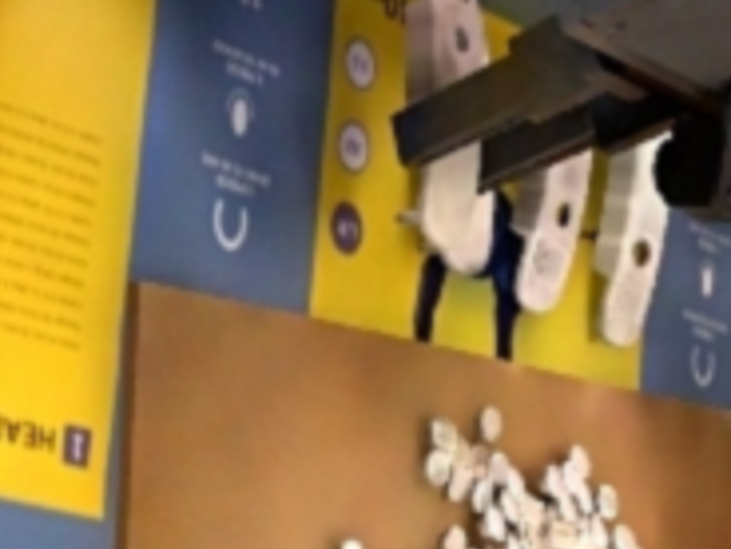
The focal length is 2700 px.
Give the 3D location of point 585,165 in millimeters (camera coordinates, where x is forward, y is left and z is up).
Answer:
(889, -72, 36)

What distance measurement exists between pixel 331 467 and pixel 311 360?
0.032 metres

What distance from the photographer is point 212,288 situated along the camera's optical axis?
0.754 metres

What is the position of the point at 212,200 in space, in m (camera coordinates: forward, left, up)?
(0.756, 0.043, 0.021)

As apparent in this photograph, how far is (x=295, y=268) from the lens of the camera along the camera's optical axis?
0.786m

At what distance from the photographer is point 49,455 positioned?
0.697 meters

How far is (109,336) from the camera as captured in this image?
71.8 cm

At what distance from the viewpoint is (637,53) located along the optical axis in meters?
0.691

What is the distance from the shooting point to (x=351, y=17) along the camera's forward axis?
0.815 metres

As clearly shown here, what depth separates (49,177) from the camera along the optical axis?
0.702 m

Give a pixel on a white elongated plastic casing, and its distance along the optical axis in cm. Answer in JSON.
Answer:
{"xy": [550, 248], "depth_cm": 87.7}

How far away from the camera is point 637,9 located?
2.193 ft

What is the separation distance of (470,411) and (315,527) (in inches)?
3.43

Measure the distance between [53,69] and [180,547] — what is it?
0.438 feet
